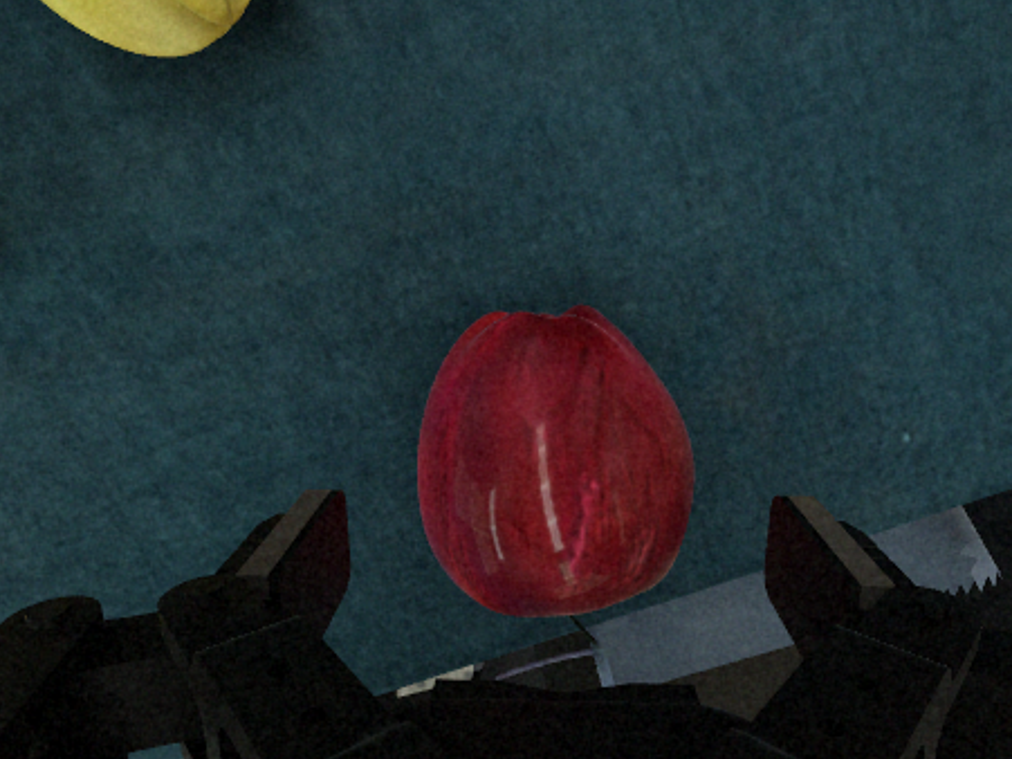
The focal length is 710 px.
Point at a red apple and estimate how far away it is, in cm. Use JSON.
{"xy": [550, 492], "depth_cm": 16.9}
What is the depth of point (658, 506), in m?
0.181
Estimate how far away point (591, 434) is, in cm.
17.3
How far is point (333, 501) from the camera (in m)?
0.136
